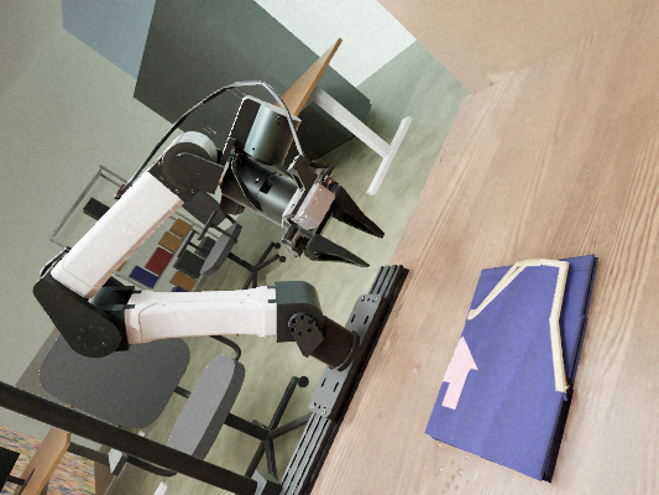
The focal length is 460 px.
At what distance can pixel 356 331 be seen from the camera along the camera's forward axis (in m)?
0.716

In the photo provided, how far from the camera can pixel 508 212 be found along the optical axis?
61.8 cm

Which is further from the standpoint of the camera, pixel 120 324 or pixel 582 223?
pixel 120 324

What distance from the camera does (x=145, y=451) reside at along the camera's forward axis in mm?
596

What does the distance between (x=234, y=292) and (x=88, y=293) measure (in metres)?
0.180

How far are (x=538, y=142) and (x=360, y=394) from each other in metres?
0.442

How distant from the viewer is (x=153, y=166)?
528 mm

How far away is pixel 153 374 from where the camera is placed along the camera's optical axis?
85.31 inches

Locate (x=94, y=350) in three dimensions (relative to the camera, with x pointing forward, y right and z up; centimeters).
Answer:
(59.7, -30.0, -13.2)

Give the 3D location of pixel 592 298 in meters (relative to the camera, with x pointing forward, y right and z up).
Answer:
(0.442, 0.257, -0.050)

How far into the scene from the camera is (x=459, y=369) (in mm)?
510

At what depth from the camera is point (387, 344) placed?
0.681m

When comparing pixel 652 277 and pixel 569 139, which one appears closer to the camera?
pixel 652 277

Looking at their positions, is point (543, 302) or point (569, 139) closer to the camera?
point (543, 302)

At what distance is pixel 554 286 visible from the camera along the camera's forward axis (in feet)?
1.524

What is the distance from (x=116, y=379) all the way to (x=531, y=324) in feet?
6.846

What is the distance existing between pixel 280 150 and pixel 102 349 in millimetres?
342

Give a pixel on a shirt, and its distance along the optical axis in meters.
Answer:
(512, 420), 0.421 meters
